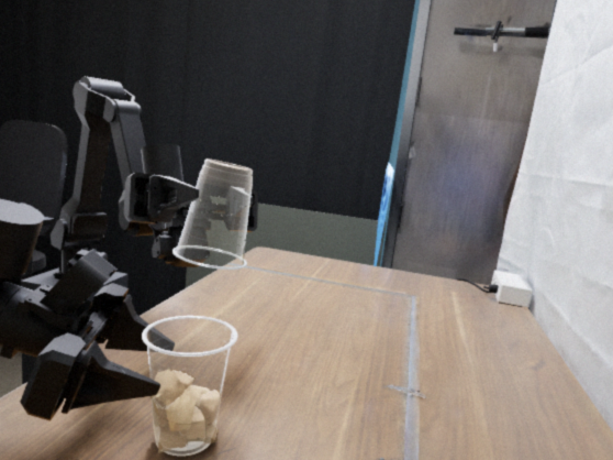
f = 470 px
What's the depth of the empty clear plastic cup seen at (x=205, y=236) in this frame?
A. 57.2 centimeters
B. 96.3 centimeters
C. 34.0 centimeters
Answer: A
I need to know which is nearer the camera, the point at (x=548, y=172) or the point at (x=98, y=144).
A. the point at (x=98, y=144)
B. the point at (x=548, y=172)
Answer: A
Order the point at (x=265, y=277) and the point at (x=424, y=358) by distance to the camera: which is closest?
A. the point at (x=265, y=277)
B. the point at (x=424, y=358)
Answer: B
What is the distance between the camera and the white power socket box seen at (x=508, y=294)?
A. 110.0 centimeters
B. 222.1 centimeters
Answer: A
